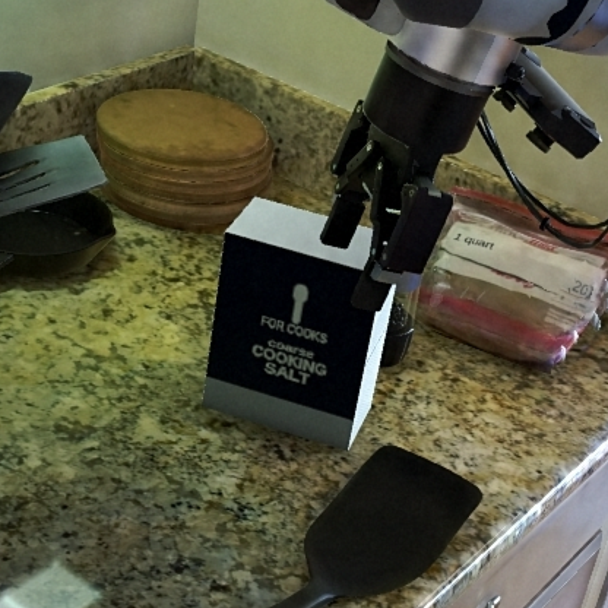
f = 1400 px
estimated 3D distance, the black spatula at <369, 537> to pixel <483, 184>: 48 centimetres.
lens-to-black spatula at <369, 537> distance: 105 centimetres.
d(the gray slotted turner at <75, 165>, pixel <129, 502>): 25 centimetres.
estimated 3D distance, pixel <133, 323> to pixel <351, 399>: 25 centimetres.
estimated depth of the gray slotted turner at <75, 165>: 103 centimetres.
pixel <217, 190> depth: 141 centimetres.
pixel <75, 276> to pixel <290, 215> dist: 29 centimetres.
